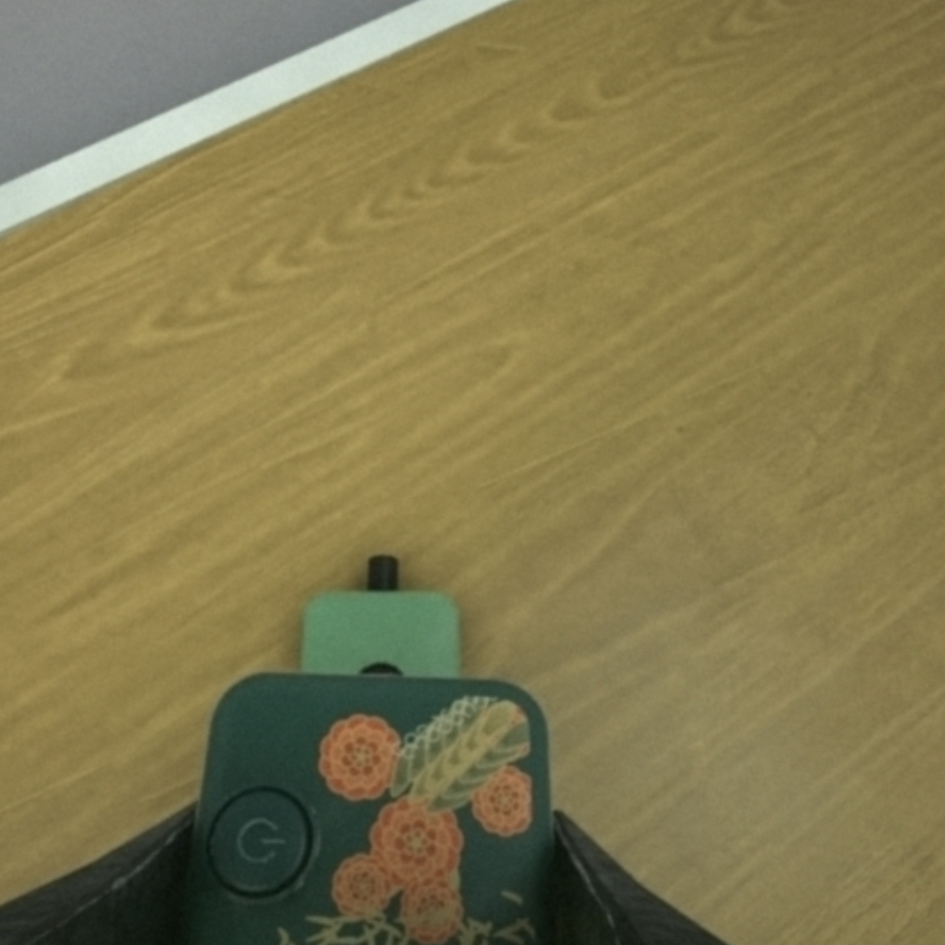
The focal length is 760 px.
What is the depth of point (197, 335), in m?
0.277
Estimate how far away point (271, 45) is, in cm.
31.9
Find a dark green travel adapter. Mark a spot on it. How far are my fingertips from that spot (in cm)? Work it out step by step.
Where the fingertips would meet: at (379, 788), depth ≈ 13.6 cm
Dark green travel adapter: at (319, 937), depth ≈ 11.2 cm
Forward = object depth - fingertip depth = 11.2 - 13.6 = -2.4 cm
Right of the fingertips ≈ -0.7 cm
Down from the fingertips ≈ 1.4 cm
Distance = √(forward² + right² + down²) = √((-2.4)² + (-0.7)² + 1.4²) = 2.9 cm
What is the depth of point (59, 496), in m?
0.256
